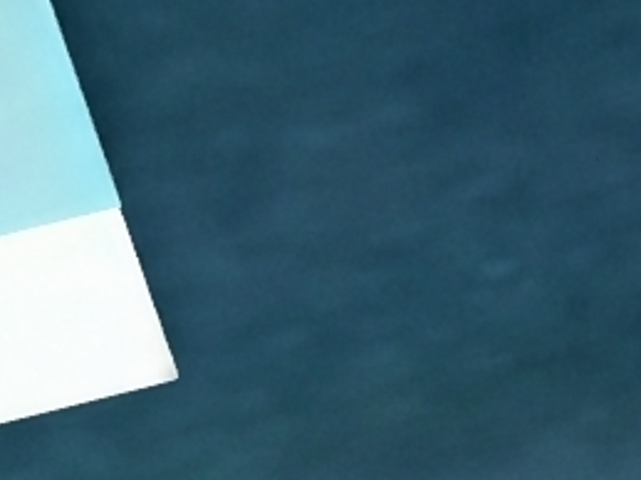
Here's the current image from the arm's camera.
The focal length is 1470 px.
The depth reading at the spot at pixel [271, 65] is 23.0 cm.
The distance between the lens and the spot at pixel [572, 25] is 23.8 cm.
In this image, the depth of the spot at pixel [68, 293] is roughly 24.5 cm.
